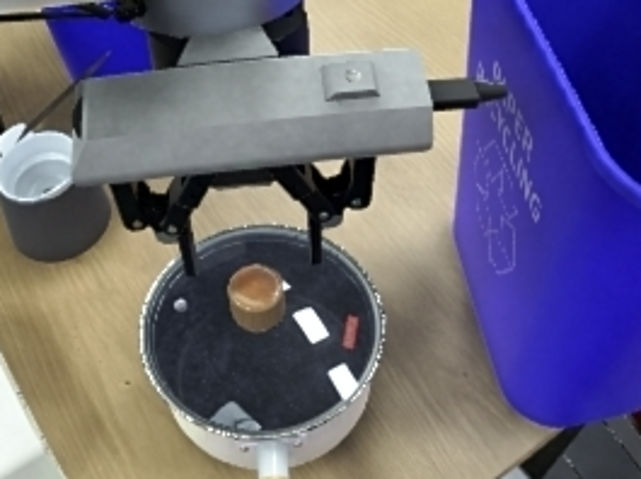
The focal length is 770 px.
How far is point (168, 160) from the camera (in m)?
0.264
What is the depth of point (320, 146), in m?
0.270
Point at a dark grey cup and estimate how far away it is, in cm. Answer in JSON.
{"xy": [32, 226], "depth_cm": 60.4}
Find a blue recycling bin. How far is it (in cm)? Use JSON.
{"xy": [572, 185], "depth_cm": 37.0}
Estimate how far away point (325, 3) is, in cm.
86.8
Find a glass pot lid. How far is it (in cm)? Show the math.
Pixel: (298, 354)
Edge pixels: (138, 332), (384, 332)
Apparent span = 384 - 138 = 246 px
Actual span ~ 17.0 cm
Depth = focal length * actual span / apparent span = 770 * 17.0 / 246 = 53.2 cm
